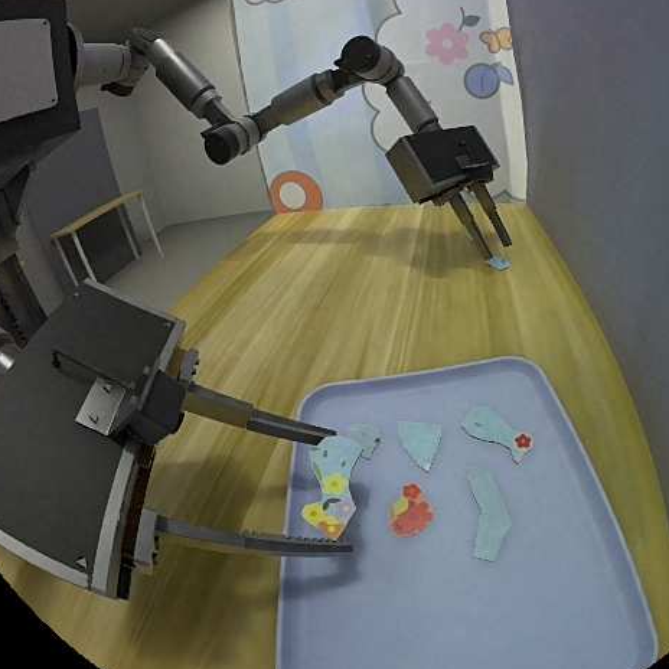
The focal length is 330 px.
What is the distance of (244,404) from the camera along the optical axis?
184 millimetres

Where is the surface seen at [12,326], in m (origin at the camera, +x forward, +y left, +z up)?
(0.420, 0.634, -0.021)

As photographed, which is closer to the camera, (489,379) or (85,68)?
(489,379)

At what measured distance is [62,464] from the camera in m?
0.09

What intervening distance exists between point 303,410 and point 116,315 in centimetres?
16.6

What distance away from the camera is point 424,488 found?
8.05 inches

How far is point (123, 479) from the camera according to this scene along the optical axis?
0.351 ft

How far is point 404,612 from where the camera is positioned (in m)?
0.14

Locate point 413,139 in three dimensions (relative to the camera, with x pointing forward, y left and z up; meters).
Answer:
(0.334, -0.092, 0.235)

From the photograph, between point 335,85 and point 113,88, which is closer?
point 335,85

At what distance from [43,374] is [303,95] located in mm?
480

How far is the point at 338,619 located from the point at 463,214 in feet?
1.41

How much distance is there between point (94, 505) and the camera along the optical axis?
92 mm

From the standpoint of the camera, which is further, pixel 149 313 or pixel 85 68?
pixel 85 68

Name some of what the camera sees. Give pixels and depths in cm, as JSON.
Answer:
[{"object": "light blue tray", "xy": [408, 606], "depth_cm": 14.4}]

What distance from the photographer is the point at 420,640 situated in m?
0.12

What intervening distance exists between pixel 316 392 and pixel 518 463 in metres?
0.17

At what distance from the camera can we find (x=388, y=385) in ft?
0.92
